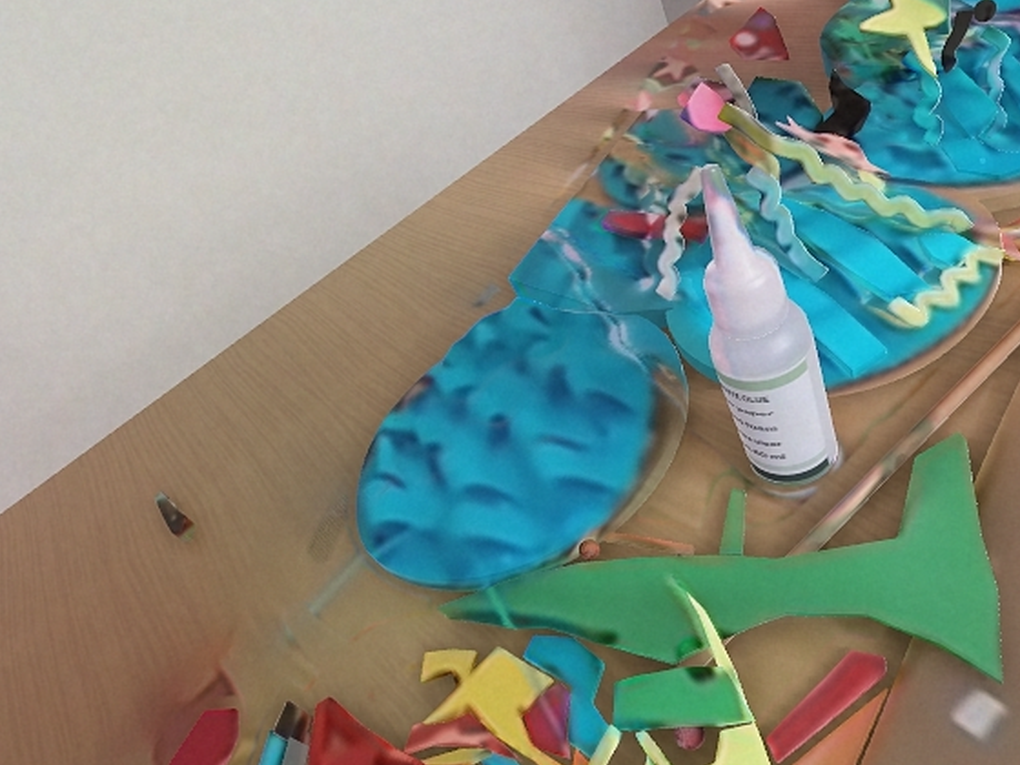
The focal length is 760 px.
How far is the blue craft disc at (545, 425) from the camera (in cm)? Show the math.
Physical size ≈ 16.2 cm
Edges: (395, 576), (650, 321)
Size in pixels = √((650 - 395)² + (576 - 321)²) = 361 px
Depth = focal length × physical size / size in pixels = 760 × 16.2 / 361 = 34.1 cm
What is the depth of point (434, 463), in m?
0.354
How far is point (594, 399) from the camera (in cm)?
33.8
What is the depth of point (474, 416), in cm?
36.5
